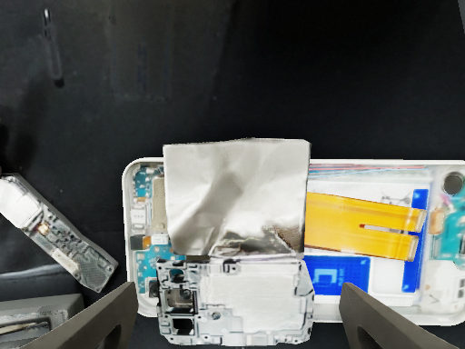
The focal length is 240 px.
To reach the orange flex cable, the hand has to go right.
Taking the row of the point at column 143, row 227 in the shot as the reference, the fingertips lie below it.
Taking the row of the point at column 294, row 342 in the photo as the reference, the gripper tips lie above it.
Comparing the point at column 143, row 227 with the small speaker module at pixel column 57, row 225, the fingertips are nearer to the point at column 143, row 227.
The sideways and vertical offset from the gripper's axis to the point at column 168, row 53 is 1 in left and 4 in up.
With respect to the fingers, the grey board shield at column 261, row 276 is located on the right.
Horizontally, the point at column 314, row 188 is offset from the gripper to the right.
